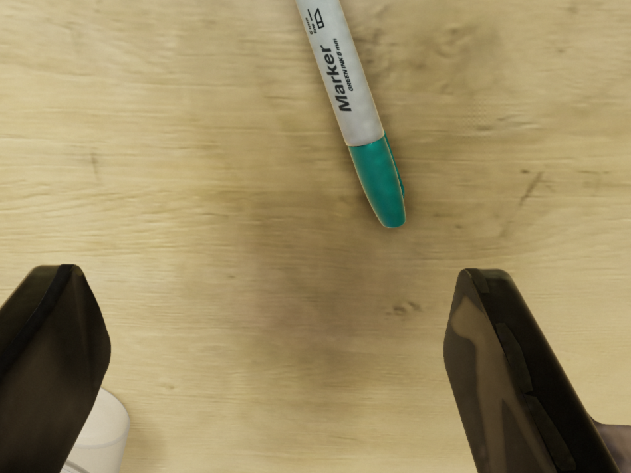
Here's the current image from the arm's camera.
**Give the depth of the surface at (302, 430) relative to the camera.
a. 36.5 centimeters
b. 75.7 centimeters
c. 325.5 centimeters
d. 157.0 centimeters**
a

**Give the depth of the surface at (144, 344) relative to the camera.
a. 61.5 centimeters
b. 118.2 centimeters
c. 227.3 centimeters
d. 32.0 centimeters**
d

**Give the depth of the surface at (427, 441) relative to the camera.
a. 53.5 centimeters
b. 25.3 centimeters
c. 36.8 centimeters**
c

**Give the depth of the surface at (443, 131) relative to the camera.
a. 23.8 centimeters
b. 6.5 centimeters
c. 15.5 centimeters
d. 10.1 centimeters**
a

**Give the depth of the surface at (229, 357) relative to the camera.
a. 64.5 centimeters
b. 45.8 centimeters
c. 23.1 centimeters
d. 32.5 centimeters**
d

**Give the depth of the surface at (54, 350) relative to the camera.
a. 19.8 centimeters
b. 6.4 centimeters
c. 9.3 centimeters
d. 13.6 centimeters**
b

